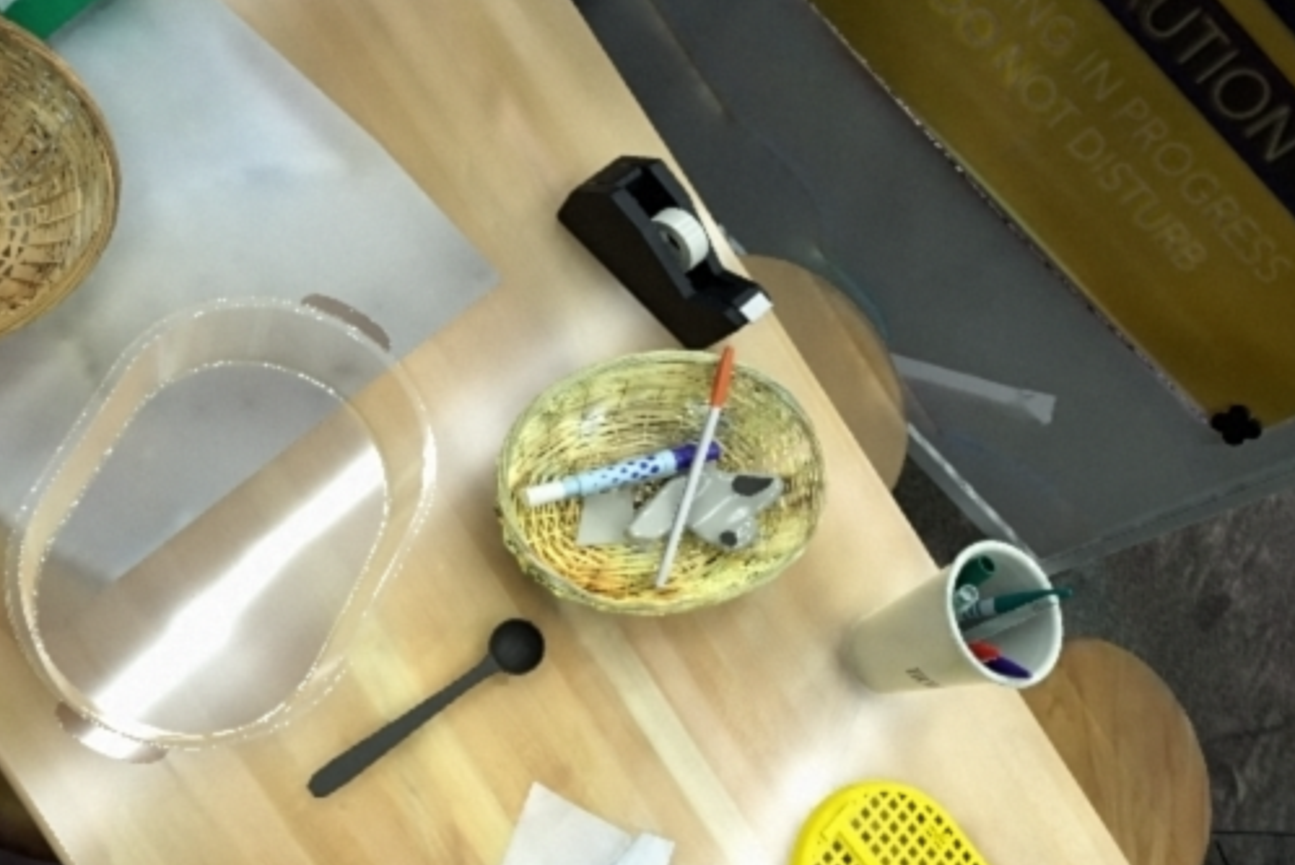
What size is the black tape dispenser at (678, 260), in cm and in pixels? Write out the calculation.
Physical size ≈ 14.5 cm
Edge pixels: (595, 174), (741, 326)
Apparent size = √((741 - 595)² + (326 - 174)²) = 211 px
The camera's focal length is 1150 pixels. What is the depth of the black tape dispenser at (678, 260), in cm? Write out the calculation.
Depth = focal length · physical size / apparent size = 1150 · 14.5 / 211 = 79.0 cm
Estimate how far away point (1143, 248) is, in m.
1.387
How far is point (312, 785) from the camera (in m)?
0.640
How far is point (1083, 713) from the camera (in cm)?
131.9
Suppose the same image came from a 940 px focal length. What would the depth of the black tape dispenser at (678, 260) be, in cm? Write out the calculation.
Depth = focal length · physical size / apparent size = 940 · 14.5 / 211 = 64.6 cm
